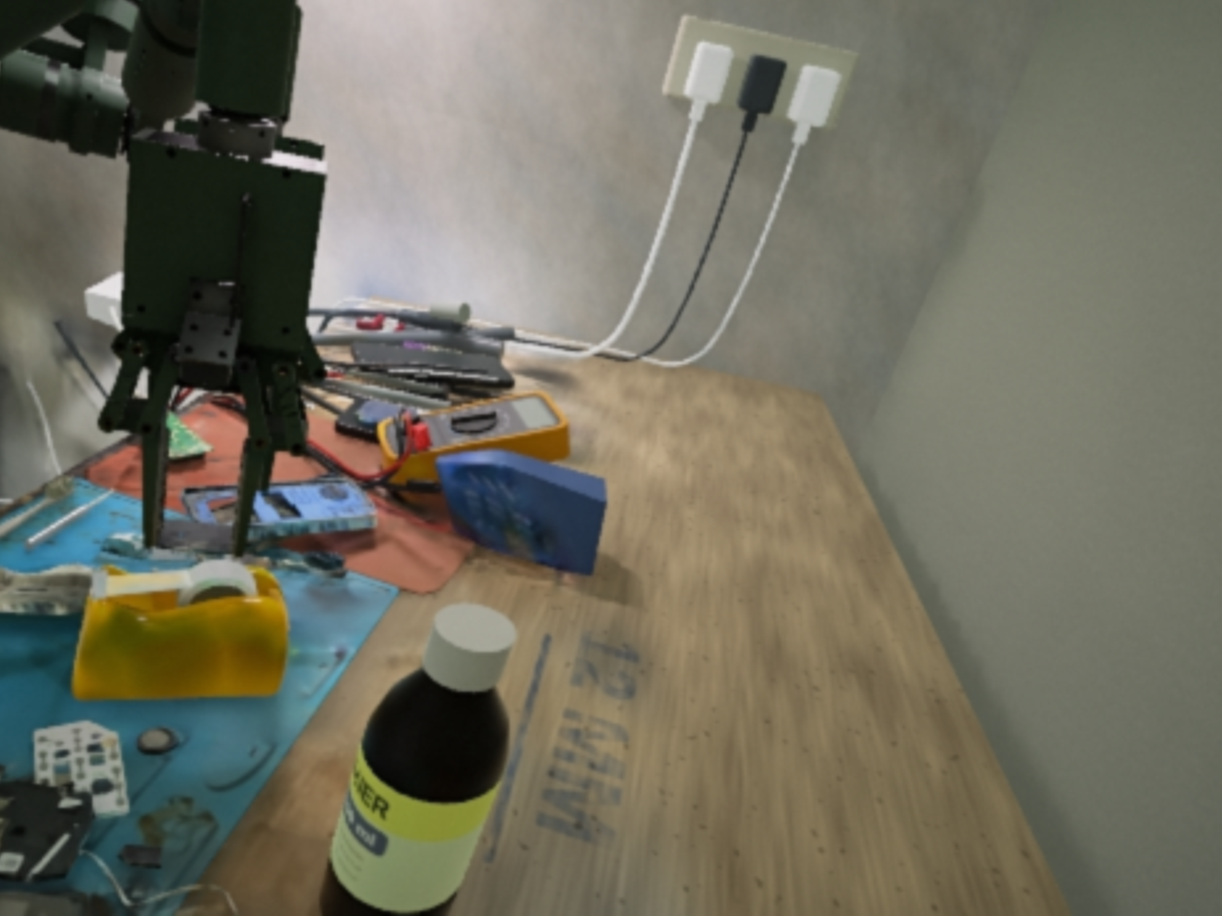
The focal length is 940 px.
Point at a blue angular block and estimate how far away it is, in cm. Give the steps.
Position in the image: (497, 497)
Edge pixels: (441, 484), (601, 530)
Size in pixels = sqrt((601 - 441)^2 + (530 - 484)^2) = 166 px
Actual size: about 12.2 cm
Distance = focal length * actual size / size in pixels = 940 * 12.2 / 166 = 69.1 cm
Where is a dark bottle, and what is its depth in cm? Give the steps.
Position in the image: (434, 753)
Edge pixels: (359, 748), (498, 787)
Size in pixels = sqrt((498 - 359)^2 + (787 - 748)^2) = 144 px
Actual size: about 5.3 cm
Distance = focal length * actual size / size in pixels = 940 * 5.3 / 144 = 34.6 cm
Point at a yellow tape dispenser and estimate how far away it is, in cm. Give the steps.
Position in the image: (236, 637)
Edge pixels: (81, 629), (287, 629)
Size in pixels = 287 - 81 = 206 px
Actual size: about 9.9 cm
Distance = focal length * actual size / size in pixels = 940 * 9.9 / 206 = 45.2 cm
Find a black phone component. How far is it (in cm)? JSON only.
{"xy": [35, 814], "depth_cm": 39.3}
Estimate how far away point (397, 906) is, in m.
0.355
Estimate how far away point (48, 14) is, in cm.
38.4
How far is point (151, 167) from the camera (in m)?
0.446
